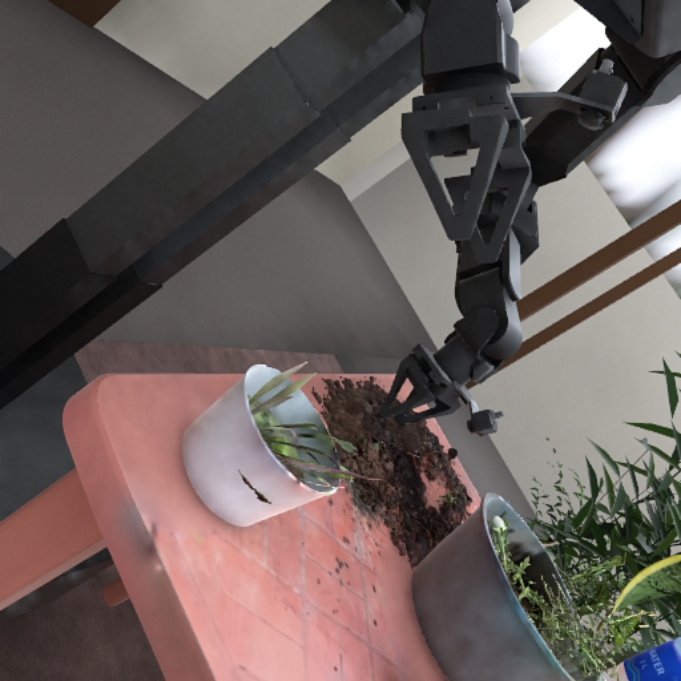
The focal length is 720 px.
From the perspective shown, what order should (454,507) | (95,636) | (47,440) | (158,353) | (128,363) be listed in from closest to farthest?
1. (454,507)
2. (47,440)
3. (95,636)
4. (128,363)
5. (158,353)

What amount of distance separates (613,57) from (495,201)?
0.248 meters

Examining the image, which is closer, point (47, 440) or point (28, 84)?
point (47, 440)

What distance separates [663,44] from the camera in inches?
29.81

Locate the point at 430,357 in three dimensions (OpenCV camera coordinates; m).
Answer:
(0.115, 0.021, 0.926)

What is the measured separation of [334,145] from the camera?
34.30 inches

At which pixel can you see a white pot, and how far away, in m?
(236,440), 0.534 m

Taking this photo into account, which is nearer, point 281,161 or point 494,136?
point 494,136

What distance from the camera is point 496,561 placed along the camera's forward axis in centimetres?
69.6

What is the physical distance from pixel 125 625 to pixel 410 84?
3.724ft

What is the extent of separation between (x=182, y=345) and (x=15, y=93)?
0.910 meters

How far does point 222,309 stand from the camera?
2562 millimetres

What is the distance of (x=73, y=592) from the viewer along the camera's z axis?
134.1 cm

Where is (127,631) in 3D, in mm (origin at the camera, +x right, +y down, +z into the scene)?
(-413, 562, 1395)

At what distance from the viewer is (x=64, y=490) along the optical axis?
55.9 centimetres

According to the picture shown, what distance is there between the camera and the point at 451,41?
50.1cm

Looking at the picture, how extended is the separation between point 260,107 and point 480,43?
0.336 meters

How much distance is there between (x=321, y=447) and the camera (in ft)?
2.047

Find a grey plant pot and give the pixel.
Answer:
[492, 648]
